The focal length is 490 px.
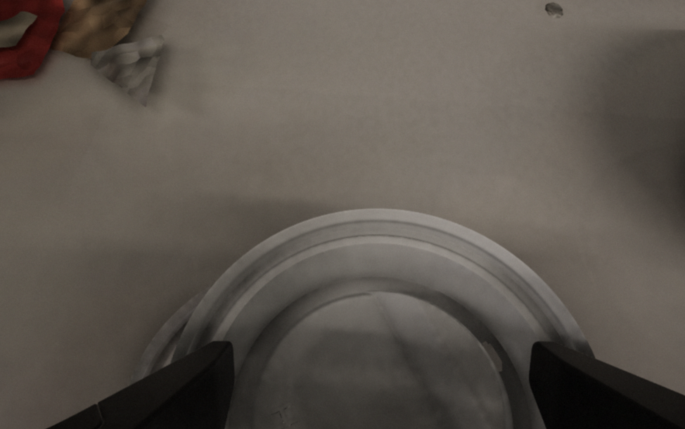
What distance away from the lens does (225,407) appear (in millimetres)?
98

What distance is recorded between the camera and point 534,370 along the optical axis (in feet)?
0.342

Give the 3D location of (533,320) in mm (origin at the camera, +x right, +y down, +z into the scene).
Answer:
(44, 25, 113)

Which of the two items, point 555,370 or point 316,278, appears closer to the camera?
point 555,370

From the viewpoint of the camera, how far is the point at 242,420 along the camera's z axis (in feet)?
0.376

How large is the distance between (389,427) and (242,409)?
0.115ft

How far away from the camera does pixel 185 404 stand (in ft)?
0.257

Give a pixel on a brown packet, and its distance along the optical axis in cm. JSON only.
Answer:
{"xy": [114, 19], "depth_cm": 26.7}

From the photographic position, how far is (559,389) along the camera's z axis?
9.2cm

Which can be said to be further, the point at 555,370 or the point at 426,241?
the point at 426,241

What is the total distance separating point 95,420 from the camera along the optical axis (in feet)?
0.218

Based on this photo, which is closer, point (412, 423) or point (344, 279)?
point (412, 423)

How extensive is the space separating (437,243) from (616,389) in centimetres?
5.6

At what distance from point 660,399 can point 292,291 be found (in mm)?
82

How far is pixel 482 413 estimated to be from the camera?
0.106 metres

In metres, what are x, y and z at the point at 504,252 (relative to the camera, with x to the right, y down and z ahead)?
(0.039, 0.009, 0.119)

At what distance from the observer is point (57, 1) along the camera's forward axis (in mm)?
271
